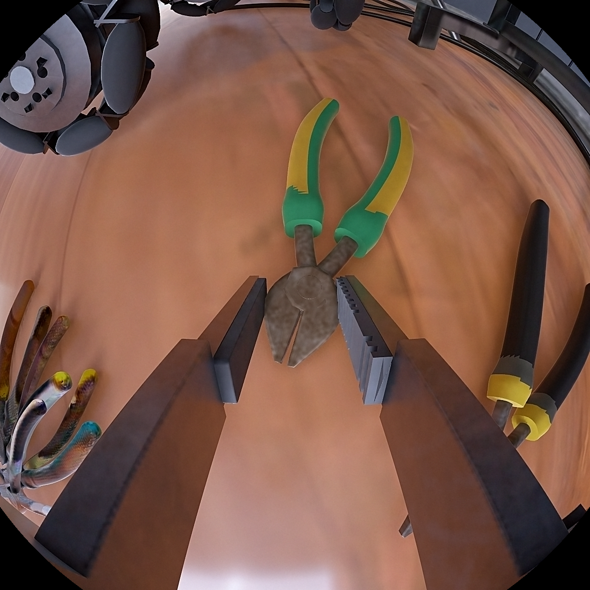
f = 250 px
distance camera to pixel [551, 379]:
3.1 inches
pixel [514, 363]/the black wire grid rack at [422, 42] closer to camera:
Pixel [514, 363]
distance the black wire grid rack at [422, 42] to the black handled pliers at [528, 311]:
14.2 inches
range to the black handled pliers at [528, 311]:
3.3 inches
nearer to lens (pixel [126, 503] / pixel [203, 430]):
Pixel [126, 503]
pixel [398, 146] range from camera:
4.2 inches
